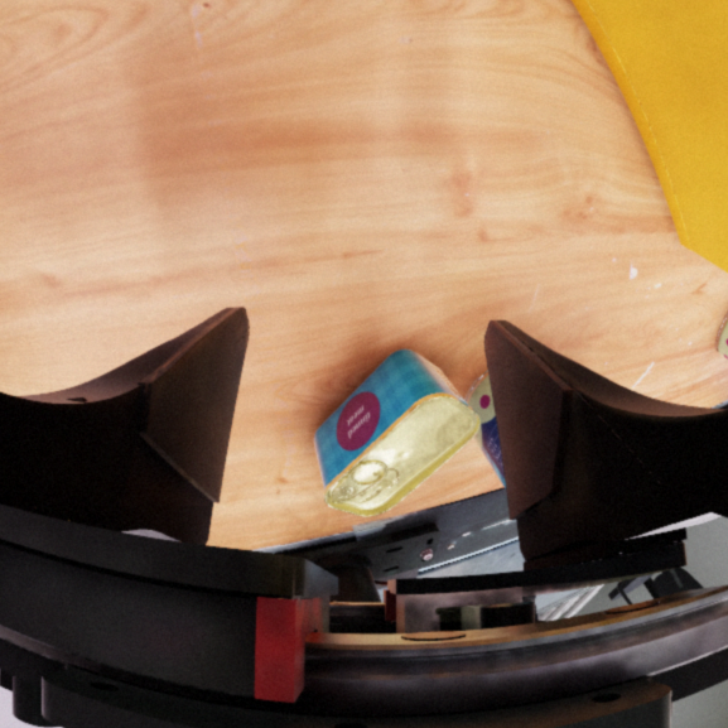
Euclidean distance to point column 309, row 319 from fingertips: 101 mm
point column 628, row 218 lateral offset relative to the gripper: right by 175 mm
forward distance from fingertips along the approach axis to point column 589, row 6: 146 mm
